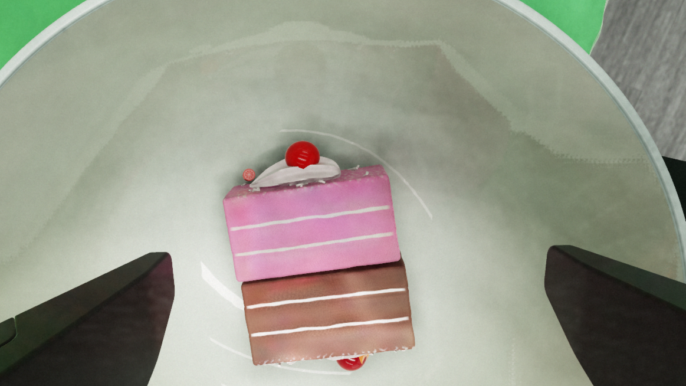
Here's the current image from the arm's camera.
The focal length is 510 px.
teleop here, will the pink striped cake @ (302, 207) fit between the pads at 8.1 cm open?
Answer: Yes
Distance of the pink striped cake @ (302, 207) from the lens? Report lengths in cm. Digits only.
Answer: 18.8
